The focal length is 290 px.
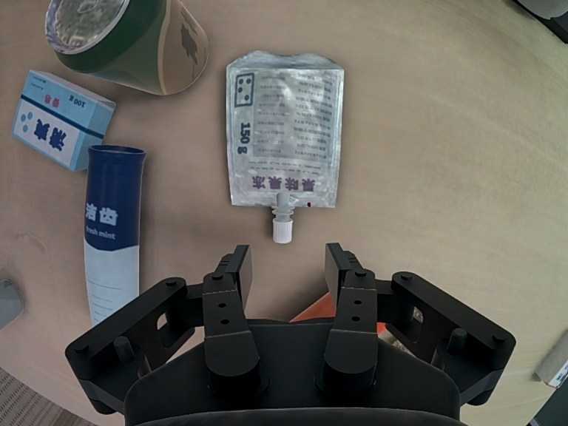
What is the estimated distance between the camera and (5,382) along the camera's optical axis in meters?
0.486

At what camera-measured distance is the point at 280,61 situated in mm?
189

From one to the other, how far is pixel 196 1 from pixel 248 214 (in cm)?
18.2

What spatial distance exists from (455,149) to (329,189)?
0.117 meters

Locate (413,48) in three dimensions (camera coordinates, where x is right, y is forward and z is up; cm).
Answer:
(10.4, 18.9, 13.2)

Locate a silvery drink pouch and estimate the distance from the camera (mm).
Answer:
[302,138], 187 mm

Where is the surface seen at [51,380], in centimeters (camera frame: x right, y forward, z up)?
(-36.9, 29.5, -26.6)

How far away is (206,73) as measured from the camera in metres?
0.197

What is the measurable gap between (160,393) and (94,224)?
16.8cm

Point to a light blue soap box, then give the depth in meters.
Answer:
[84,122], 0.177 meters

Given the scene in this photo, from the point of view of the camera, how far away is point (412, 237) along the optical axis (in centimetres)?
22.9

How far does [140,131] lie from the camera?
0.682ft

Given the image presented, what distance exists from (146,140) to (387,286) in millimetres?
204

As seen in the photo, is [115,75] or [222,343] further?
[115,75]

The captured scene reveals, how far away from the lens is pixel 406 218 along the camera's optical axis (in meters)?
0.225

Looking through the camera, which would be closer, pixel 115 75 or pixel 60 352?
pixel 115 75

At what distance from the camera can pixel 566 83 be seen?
0.185 metres

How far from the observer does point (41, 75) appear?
16.5 cm
